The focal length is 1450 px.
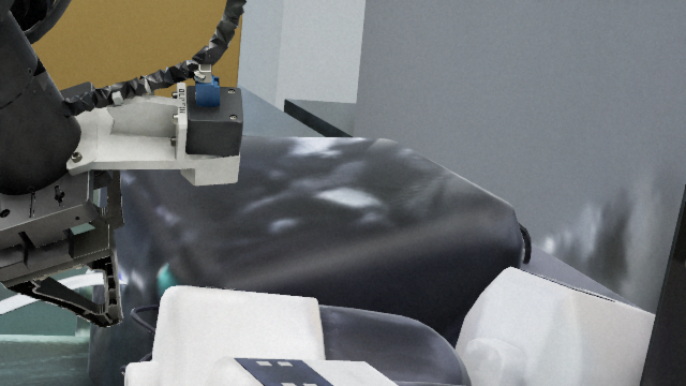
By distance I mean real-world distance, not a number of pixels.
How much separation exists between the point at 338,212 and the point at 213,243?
0.307 feet

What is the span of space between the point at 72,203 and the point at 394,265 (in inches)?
11.57

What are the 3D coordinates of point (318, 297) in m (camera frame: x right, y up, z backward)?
(-0.016, -0.069, -0.961)

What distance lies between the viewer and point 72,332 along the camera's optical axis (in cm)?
129.8

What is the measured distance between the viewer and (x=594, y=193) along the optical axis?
1580mm

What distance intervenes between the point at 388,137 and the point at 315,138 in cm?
122.9

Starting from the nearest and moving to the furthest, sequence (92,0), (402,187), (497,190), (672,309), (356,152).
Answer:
(672,309)
(402,187)
(356,152)
(497,190)
(92,0)

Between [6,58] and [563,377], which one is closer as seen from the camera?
[6,58]

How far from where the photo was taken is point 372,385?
0.721m

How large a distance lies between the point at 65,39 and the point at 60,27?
2.3 centimetres

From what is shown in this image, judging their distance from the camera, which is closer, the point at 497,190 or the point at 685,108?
the point at 685,108

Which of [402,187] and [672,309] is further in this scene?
[402,187]

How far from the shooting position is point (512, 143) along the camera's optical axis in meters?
1.824

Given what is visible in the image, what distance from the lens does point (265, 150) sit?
1113 mm

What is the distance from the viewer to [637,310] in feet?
3.064

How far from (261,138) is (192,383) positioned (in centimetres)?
35.0

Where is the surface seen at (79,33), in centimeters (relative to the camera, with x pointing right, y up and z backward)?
(-47.7, 28.9, -263.8)

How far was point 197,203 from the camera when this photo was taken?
40.34 inches

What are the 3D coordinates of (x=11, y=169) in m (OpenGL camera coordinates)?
(-0.171, 0.012, -0.748)

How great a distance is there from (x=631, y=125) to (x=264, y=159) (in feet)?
1.775

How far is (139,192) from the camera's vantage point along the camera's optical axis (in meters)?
1.047

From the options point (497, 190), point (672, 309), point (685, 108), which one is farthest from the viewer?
point (497, 190)

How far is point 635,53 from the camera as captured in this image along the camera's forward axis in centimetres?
149.9
